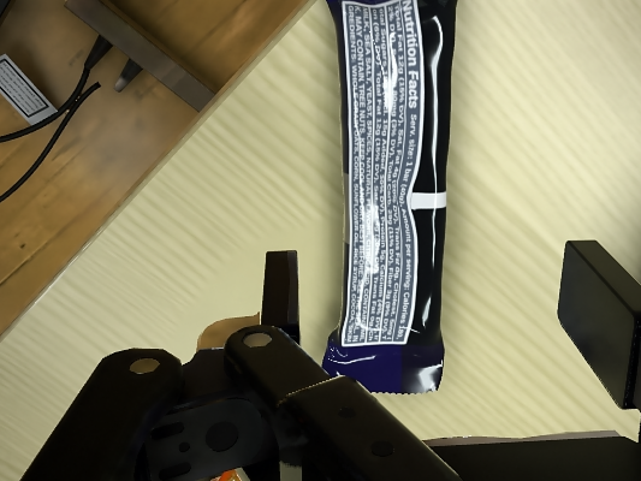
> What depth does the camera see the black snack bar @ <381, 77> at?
The depth is 23.4 cm.
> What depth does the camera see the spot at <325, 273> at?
The depth is 28.0 cm.
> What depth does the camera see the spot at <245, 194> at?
The depth is 26.7 cm.
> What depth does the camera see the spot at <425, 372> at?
The depth is 27.8 cm.
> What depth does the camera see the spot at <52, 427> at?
The depth is 30.2 cm.
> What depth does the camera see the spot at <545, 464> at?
The depth is 9.7 cm.
